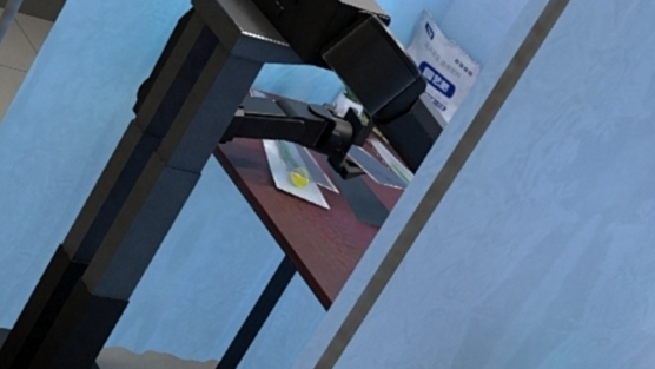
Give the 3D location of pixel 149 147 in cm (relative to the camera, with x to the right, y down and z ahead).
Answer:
(-29.5, -6.0, 312.7)

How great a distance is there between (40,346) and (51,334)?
0.114 ft

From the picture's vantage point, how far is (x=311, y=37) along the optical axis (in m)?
2.962

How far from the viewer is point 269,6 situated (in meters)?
3.051

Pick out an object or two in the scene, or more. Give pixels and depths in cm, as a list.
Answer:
- flat white panel (311,170): 359.3 cm

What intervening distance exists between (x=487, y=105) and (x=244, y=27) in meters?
0.520

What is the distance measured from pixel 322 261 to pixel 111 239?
0.424m

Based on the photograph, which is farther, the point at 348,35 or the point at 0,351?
the point at 0,351

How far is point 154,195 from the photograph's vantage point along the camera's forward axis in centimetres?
306.5

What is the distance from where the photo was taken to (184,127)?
3.023 meters

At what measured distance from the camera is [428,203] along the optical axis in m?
2.653

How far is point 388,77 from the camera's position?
2883 mm

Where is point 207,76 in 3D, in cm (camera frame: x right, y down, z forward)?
(-19.0, -17.2, 300.0)

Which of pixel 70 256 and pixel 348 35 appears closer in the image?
pixel 348 35

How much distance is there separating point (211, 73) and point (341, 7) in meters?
0.236

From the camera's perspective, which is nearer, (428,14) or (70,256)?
(70,256)

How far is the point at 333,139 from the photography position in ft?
11.667

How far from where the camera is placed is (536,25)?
255.2 centimetres
